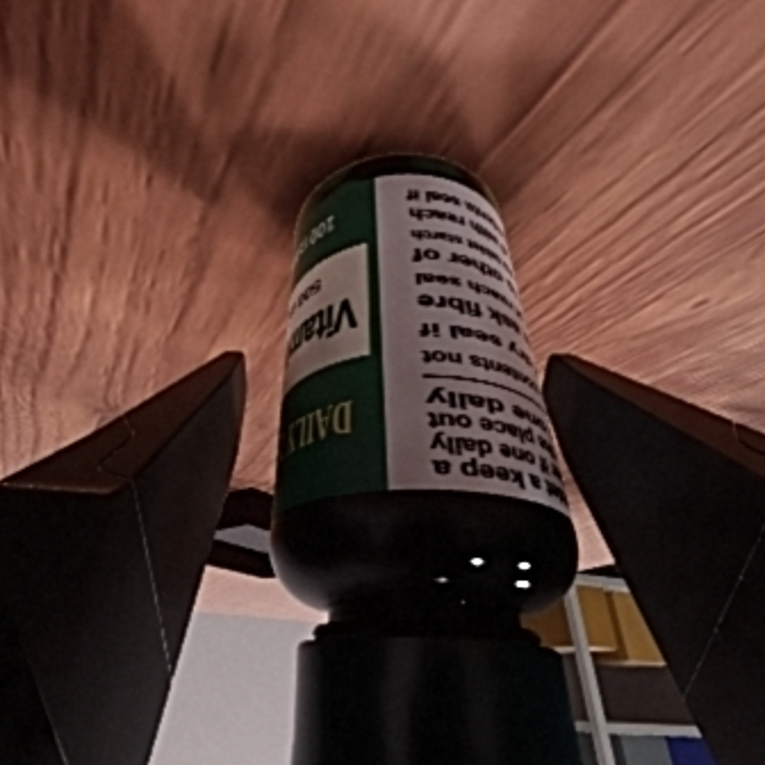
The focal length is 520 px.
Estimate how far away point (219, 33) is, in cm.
9.5
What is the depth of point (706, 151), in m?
0.11
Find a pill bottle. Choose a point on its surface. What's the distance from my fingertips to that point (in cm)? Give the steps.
Where the fingertips would meet: pixel (396, 377), depth ~ 11.1 cm
Pill bottle: pixel (408, 508), depth ~ 6.8 cm
Forward = object depth - fingertip depth = 6.8 - 11.1 = -4.3 cm
Right of the fingertips ~ -0.5 cm
Down from the fingertips ~ 1.3 cm
Total distance = sqrt(forward**2 + right**2 + down**2) = sqrt((-4.3)**2 + (-0.5)**2 + 1.3**2) = 4.5 cm
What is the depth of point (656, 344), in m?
0.17
